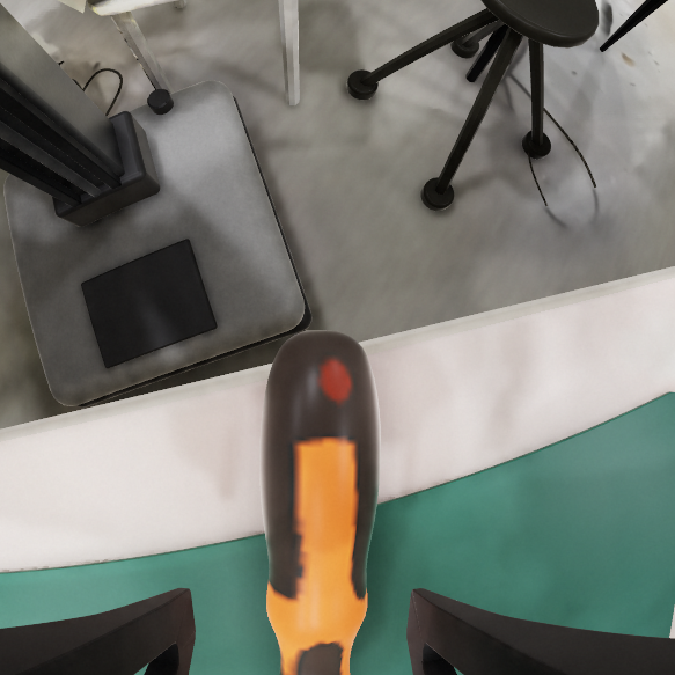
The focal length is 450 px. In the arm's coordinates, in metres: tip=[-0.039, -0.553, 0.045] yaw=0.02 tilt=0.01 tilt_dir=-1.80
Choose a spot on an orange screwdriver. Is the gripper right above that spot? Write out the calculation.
Orange screwdriver: pixel (322, 562)
Where the gripper would land: (301, 597)
Gap right in the image ≈ 0.005 m
Gap up in the image ≈ 0.012 m
Image right, in the arm's axes = (cos(yaw), sin(yaw)) = (cos(0.02), sin(0.02)) = (1.000, 0.020)
Image up, in the arm's axes = (-sin(yaw), cos(yaw)) = (-0.020, 1.000)
Move = gap right · image right + gap up · image up = 0.005 · (1.000, 0.020) + 0.012 · (-0.020, 1.000) = (0.005, 0.012) m
Target = tip + move = (-0.039, -0.553) + (0.005, 0.012) = (-0.034, -0.541) m
Distance to move = √(0.005² + 0.012²) = 0.013 m
Lined up (within 0.02 m)? 0.013 < 0.02, so yes
